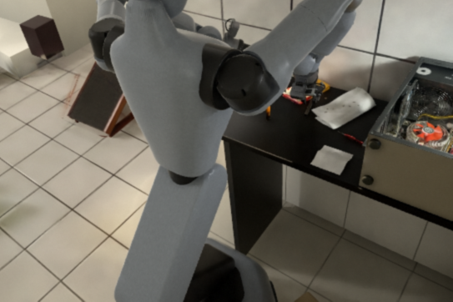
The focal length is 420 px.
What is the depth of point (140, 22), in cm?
86.5
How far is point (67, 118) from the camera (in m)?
2.978
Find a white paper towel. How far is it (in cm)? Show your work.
Pixel: (356, 104)
Edges: (319, 121), (370, 95)
Apparent span = √((370 - 319)² + (121 - 95)²) = 57 px
Real span ≈ 19.3 cm
Depth = focal length · real span / apparent span = 420 · 19.3 / 57 = 142.2 cm
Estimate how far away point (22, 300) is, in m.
1.924
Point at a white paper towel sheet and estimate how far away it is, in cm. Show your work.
Pixel: (321, 160)
Edges: (316, 153), (345, 164)
Apparent span = √((345 - 316)² + (164 - 153)²) = 31 px
Real span ≈ 8.7 cm
Depth = focal length · real span / apparent span = 420 · 8.7 / 31 = 117.9 cm
